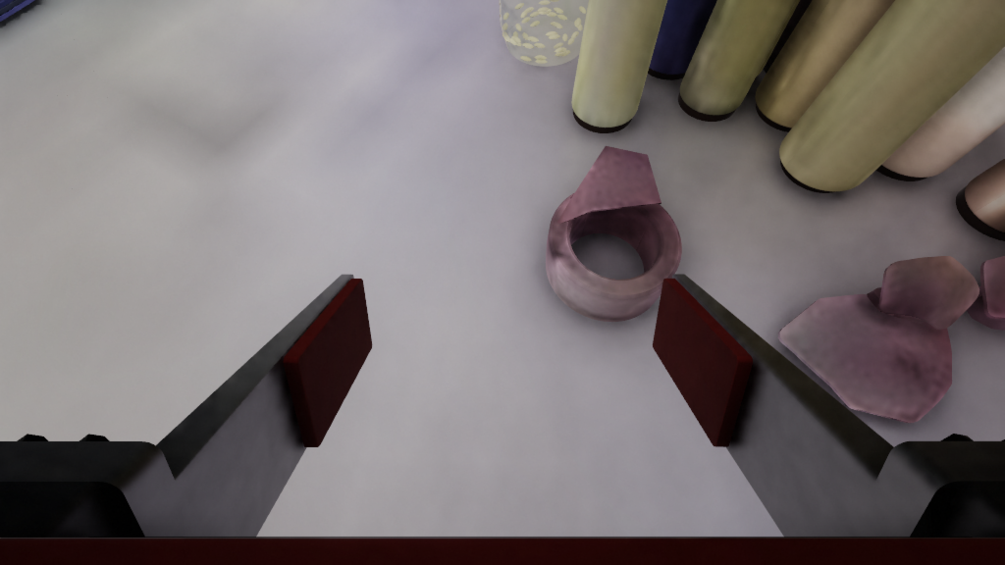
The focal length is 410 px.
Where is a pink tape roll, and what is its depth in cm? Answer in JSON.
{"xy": [631, 193], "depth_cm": 20.1}
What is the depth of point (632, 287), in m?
0.184
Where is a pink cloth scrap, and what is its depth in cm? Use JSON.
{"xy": [898, 362], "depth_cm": 17.9}
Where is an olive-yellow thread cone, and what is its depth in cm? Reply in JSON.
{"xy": [897, 89], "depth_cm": 17.7}
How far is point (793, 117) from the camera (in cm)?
24.4
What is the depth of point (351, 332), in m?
0.110
